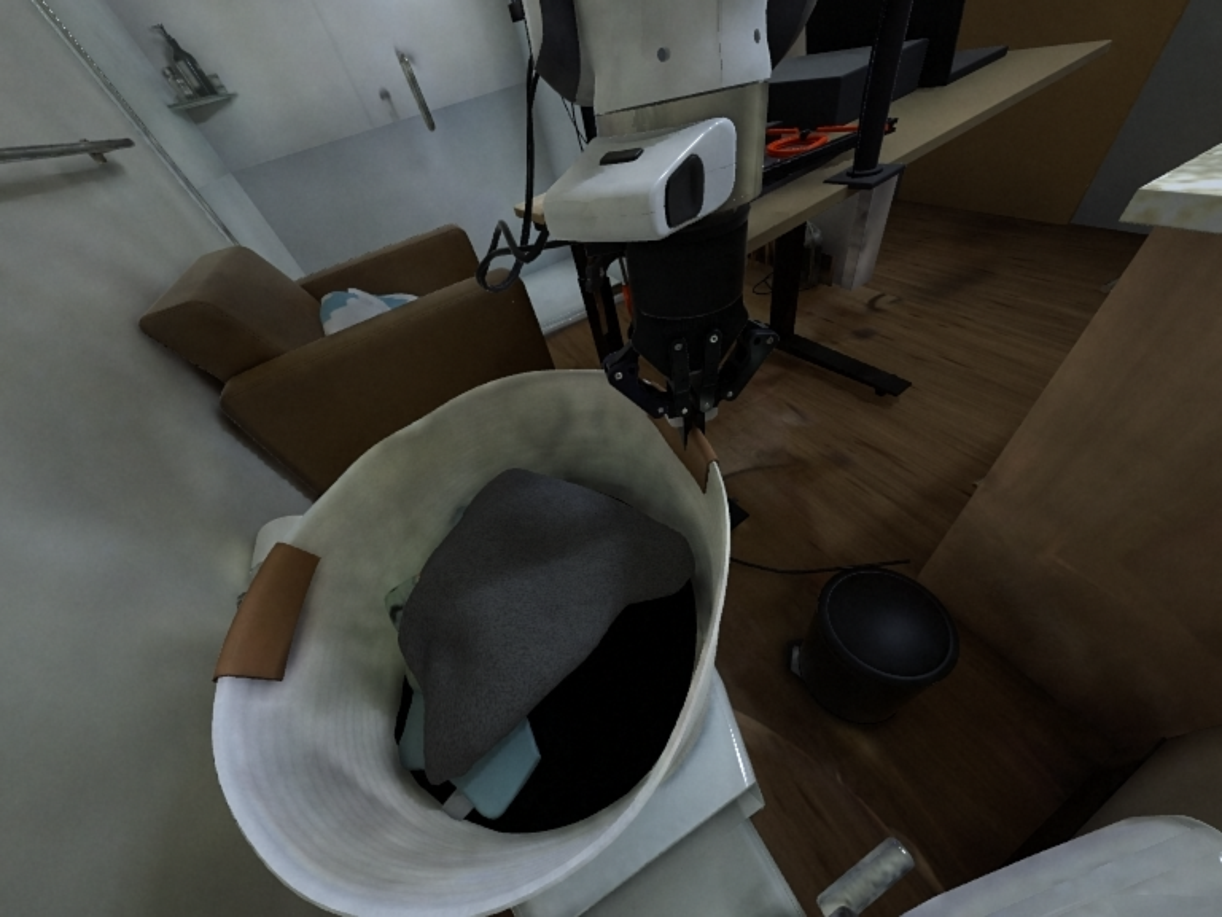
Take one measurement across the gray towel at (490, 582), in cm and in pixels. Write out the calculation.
Physical size ≈ 16.5 cm
Edge pixels: (448, 533), (569, 673)
Size in the image = √((569 - 448)² + (673 - 533)²) = 185 px
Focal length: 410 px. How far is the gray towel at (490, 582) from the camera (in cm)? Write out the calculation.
Distance = focal length × physical size / size in the image = 410 × 16.5 / 185 = 36.6 cm
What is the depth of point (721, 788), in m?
0.46
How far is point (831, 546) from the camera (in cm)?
108.7
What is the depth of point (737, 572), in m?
1.09
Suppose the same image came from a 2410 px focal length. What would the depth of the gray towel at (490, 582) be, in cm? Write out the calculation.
Distance = focal length × physical size / size in the image = 2410 × 16.5 / 185 = 214.9 cm
